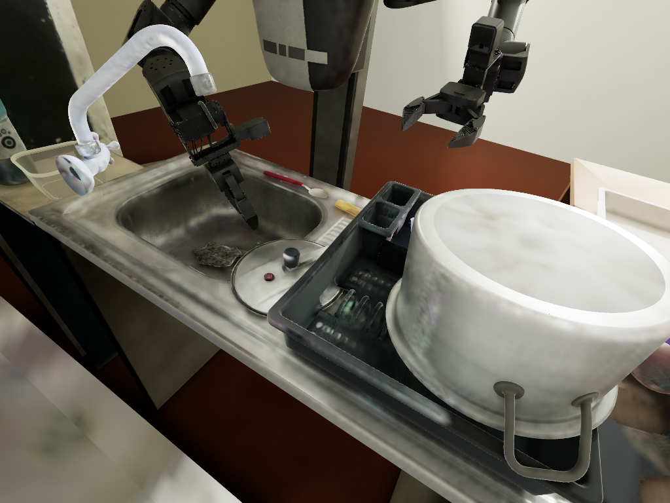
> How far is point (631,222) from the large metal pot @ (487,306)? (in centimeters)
The Euclidean distance from point (631,222) to the large metal pot @ (487,306) measures 100.5 centimeters.
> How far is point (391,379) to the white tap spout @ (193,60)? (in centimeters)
Between point (391,379) and the white tap spout @ (193,60), the distance is 40.1 centimeters.
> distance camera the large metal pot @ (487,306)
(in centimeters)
From the lens, the large metal pot @ (487,306) is about 27.2 centimeters away.
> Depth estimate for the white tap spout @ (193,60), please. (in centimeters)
The distance between the lens and the white tap spout @ (193,60) is 33.3 centimeters.
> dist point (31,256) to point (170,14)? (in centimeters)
The straight-line distance between point (31,256) and point (170,14) is 74.6 centimeters.
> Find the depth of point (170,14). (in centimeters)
Point (170,14) has a depth from the camera of 76.1 centimeters.
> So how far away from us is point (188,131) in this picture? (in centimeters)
In this image, the depth of point (188,131) is roughly 59.7 centimeters.
